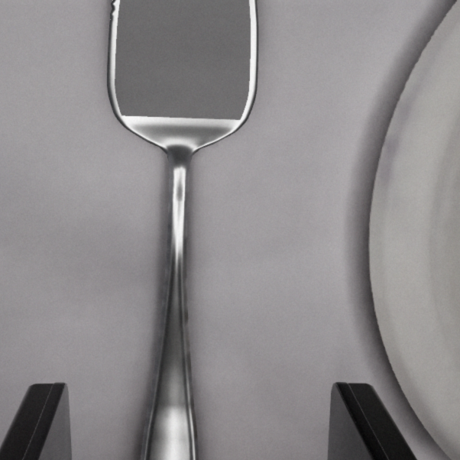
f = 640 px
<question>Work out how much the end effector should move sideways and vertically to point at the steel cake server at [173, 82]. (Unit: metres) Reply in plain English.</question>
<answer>Move the gripper 0.006m to the left and 0.055m up.</answer>
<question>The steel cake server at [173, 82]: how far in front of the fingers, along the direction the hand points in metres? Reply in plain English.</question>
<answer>Still 0.104m.</answer>
